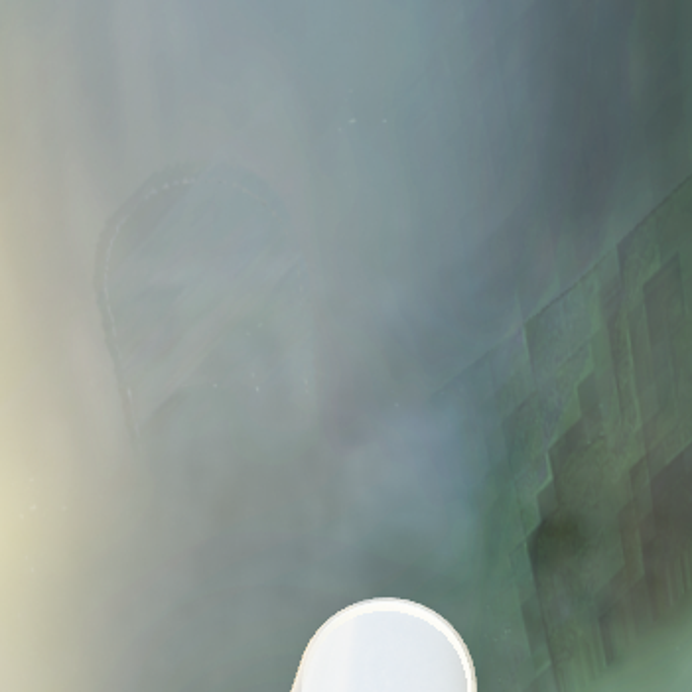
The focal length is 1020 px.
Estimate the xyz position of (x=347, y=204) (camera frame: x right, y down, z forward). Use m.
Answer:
(0.001, -0.041, 0.294)

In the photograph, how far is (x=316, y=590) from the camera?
0.997 feet

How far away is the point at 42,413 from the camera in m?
0.307

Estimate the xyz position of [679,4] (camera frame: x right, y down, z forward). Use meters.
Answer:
(0.094, -0.096, 0.280)

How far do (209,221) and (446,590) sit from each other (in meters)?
0.128

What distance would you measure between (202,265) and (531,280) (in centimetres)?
9.5

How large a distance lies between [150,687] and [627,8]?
0.241 m

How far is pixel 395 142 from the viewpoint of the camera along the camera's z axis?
11.45 inches

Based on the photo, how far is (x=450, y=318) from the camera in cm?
29.3

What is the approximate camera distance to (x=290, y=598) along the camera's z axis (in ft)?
1.000

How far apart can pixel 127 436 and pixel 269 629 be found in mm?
71

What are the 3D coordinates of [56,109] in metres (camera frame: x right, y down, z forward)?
(-0.083, -0.068, 0.299)

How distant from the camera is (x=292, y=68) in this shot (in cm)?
29.2

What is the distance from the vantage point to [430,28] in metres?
0.287

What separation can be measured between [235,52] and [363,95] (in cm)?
3.9

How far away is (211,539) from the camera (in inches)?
12.03

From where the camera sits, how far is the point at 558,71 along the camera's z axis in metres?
0.285
